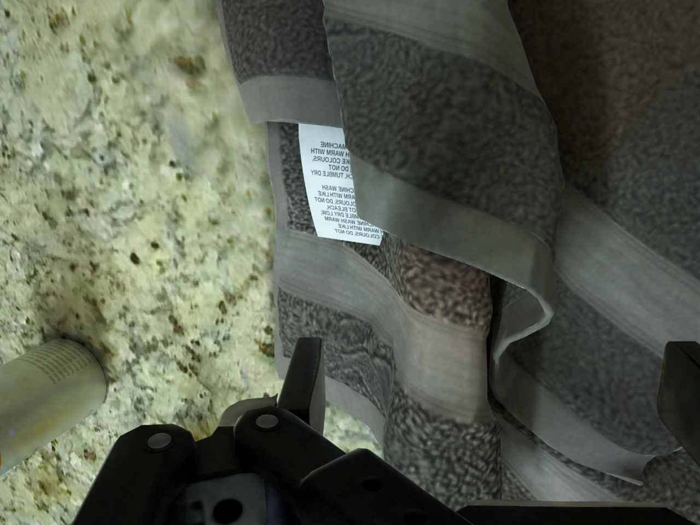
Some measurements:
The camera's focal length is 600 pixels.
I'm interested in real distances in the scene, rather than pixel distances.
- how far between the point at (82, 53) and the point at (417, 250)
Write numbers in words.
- Twenty-two centimetres
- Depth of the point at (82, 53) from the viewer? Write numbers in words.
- Thirty-one centimetres
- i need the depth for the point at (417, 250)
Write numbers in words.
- Twenty centimetres
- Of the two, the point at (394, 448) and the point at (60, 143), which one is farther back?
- The point at (60, 143)
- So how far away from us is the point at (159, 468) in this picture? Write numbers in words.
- Ten centimetres
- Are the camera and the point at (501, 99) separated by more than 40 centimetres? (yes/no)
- No
